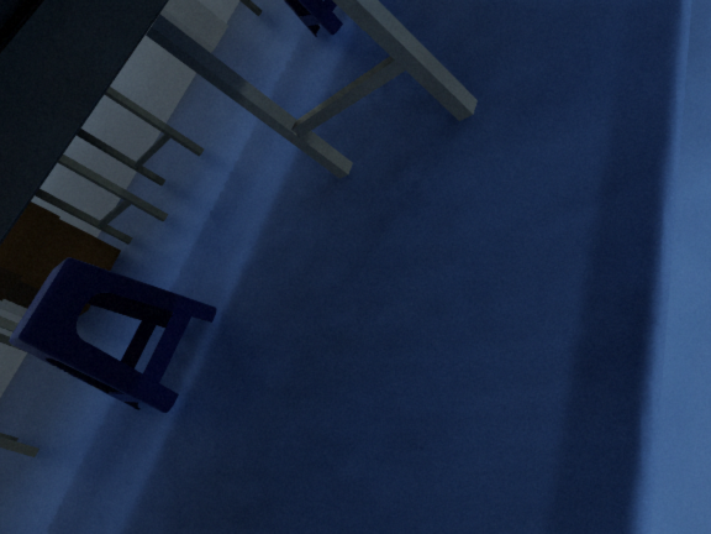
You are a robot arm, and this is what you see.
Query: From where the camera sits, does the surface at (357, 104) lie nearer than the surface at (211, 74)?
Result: No
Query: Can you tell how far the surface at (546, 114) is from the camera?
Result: Approximately 94.1 cm
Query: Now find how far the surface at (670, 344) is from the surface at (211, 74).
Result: Approximately 112.4 cm
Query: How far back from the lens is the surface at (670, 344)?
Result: Approximately 56.8 cm
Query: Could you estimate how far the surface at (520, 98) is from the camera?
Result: Approximately 102.9 cm
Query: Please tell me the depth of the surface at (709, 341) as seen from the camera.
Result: Approximately 53.7 cm
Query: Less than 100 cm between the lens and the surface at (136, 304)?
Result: No
